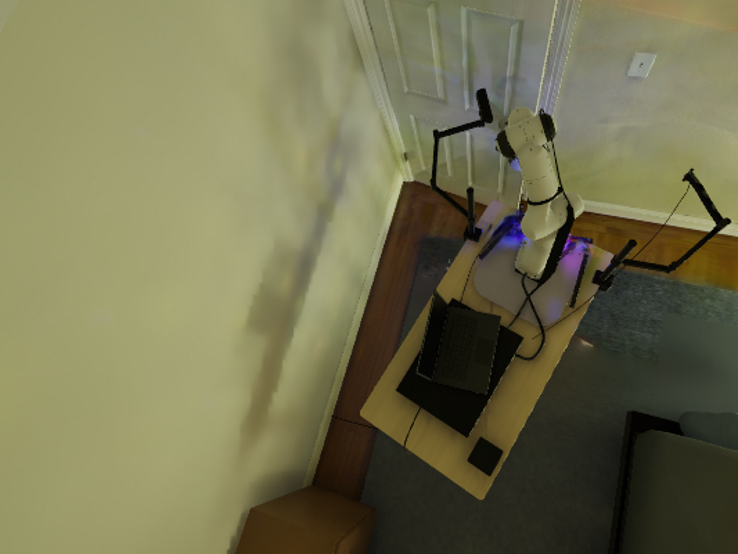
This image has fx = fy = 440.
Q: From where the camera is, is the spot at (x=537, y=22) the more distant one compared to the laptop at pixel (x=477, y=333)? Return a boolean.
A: false
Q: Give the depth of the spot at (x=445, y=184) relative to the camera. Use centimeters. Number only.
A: 312
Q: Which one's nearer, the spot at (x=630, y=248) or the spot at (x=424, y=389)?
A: spot at (x=630, y=248)
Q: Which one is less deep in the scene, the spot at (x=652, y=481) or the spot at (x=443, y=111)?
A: spot at (x=652, y=481)
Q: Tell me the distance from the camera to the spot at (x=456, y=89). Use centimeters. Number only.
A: 212
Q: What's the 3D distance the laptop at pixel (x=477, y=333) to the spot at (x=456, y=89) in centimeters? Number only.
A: 118
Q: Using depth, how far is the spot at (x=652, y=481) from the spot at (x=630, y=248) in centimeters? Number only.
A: 118
